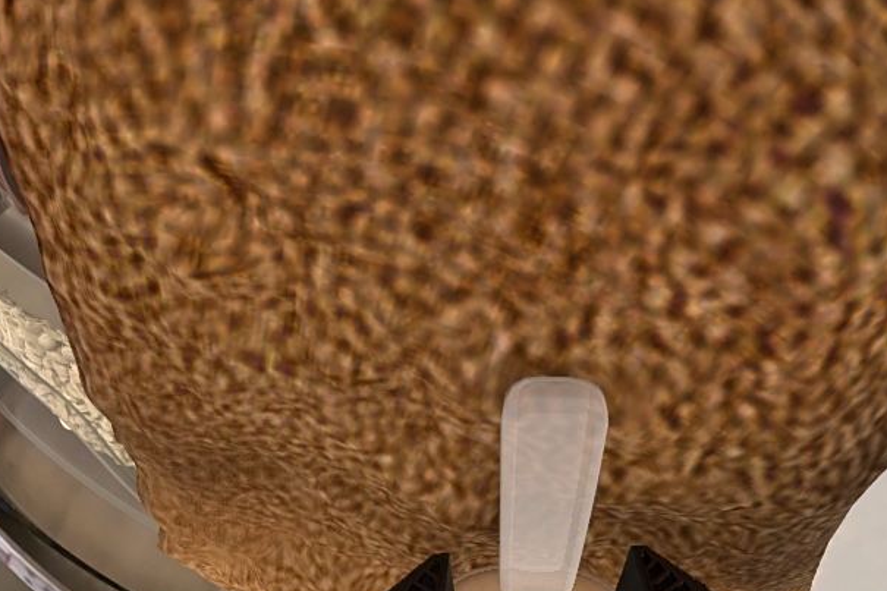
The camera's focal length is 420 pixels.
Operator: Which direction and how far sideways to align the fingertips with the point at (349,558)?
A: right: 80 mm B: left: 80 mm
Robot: B
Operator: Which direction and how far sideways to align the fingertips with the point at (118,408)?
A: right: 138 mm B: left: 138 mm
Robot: B
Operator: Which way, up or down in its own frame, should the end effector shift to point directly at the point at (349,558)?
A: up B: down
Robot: B
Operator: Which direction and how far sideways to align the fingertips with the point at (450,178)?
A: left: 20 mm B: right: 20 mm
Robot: A
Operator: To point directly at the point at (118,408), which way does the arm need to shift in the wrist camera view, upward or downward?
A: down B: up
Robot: B
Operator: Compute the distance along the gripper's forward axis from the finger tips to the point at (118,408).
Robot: 8 mm.
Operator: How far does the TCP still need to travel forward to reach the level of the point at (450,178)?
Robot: 7 mm.
